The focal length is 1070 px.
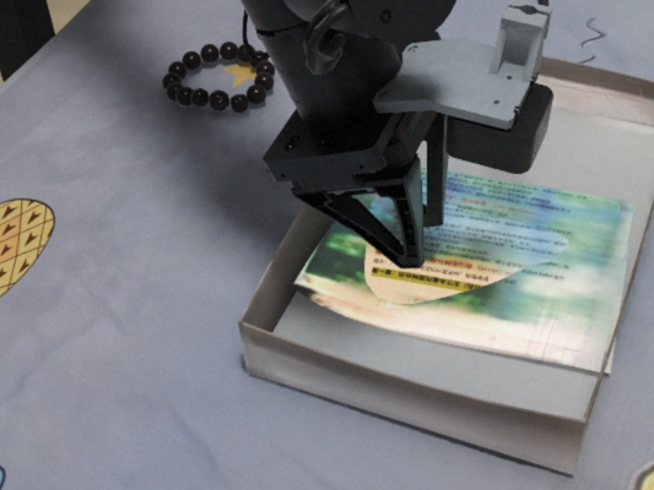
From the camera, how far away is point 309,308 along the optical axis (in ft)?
2.04

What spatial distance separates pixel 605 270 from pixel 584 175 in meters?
0.09

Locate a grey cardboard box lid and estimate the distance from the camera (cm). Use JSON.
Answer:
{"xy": [475, 402], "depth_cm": 52.3}

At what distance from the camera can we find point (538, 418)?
0.52 meters

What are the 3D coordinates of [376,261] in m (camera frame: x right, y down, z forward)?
(0.030, 0.010, 0.643)

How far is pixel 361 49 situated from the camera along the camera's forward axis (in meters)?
0.50

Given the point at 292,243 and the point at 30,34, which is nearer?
the point at 292,243

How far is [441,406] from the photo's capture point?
0.54 m

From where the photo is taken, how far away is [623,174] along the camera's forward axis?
0.69 metres

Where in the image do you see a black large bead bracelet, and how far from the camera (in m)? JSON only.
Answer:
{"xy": [198, 98], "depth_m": 0.751}

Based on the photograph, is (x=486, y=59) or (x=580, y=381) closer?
(x=486, y=59)

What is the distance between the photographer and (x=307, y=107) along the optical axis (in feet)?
1.70

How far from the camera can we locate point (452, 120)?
484mm

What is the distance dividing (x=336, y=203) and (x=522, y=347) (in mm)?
133

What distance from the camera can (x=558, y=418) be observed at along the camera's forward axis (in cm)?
51.1

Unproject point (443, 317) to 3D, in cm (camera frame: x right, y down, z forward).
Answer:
(6.7, 4.2, 60.8)

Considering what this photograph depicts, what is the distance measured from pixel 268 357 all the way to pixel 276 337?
0.02 meters

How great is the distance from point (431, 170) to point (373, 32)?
16.8 cm

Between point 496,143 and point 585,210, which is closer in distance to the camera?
point 496,143
